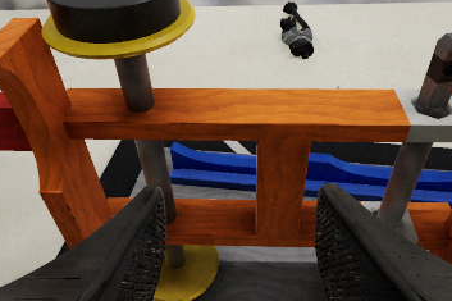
1. How far across, left or right, is the axle seen at <451, 42> from the jaws? Give it in millimetres.
right 62 millimetres
2. How far across, left or right, is the spot at pixel <314, 132> from the jaws? Give it in millimetres.
right 25 millimetres
3. How far across, left or right, is the spot at pixel <254, 191> from the jaws? Give it in millimetres.
right 11 millimetres
4. How far across, left or right, is the spot at pixel <8, 119> from the jaws? Give it in millimetres.
left 77 millimetres
